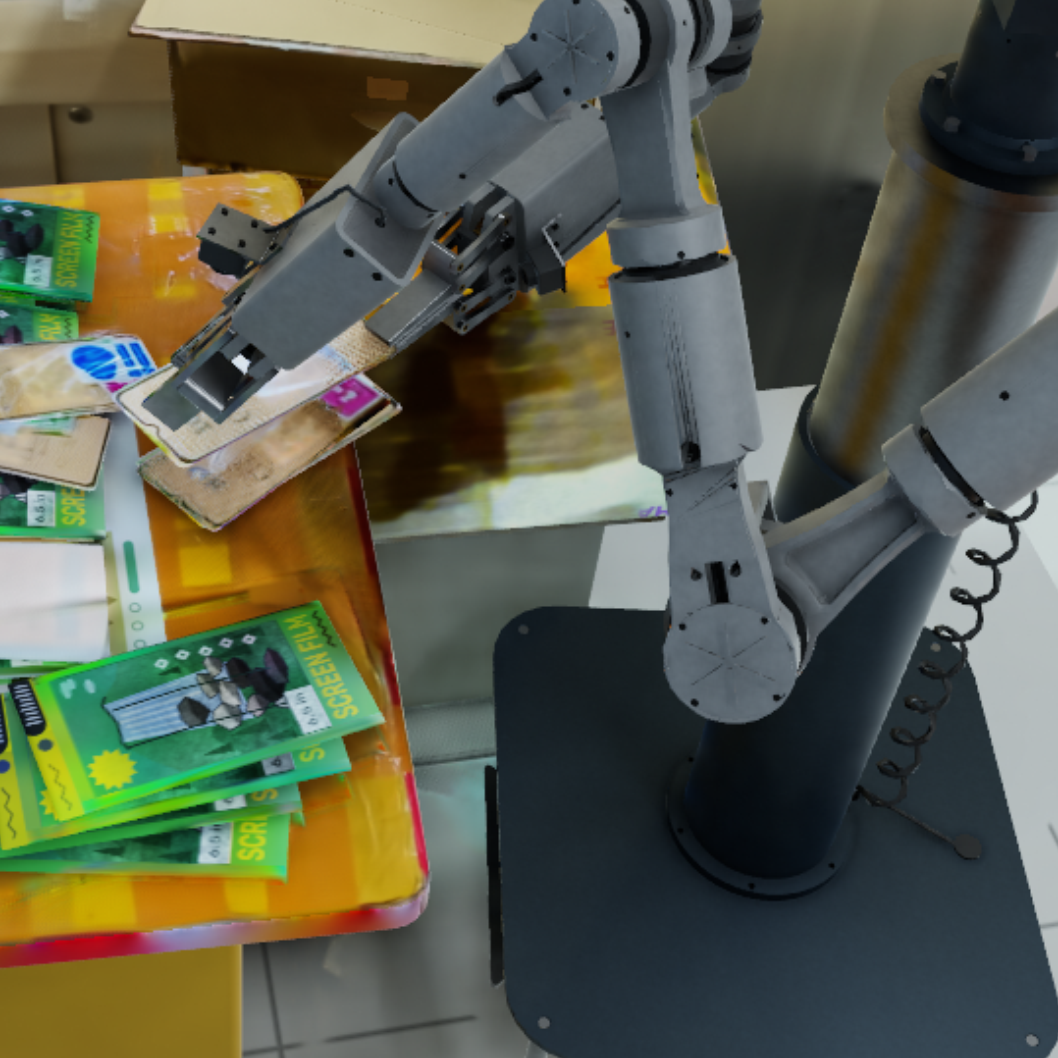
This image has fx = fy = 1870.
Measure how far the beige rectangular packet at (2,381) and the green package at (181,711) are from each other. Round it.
Close to 28 cm.

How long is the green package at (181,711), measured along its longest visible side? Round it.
close to 19 cm

